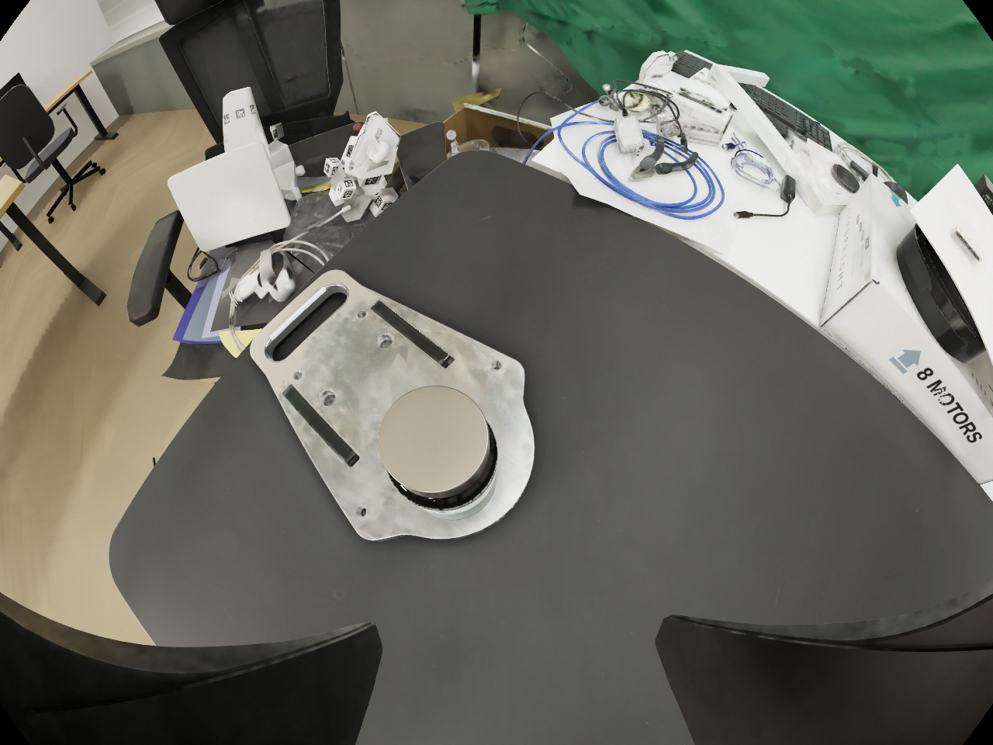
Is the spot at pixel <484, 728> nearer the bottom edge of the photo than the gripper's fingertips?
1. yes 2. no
1

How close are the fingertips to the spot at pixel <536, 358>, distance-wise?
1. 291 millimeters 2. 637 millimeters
1

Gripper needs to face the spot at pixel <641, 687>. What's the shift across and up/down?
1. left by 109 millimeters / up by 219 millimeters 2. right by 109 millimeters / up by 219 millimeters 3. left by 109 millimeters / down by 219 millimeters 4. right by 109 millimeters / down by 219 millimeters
4

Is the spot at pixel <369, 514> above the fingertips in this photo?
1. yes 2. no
1

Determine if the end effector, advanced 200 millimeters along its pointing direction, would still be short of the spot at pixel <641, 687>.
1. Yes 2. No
2

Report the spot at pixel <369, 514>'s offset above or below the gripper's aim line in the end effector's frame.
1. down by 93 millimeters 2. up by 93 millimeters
1

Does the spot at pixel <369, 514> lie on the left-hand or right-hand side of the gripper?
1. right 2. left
2

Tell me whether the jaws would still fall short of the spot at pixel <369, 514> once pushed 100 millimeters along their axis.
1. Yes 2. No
1

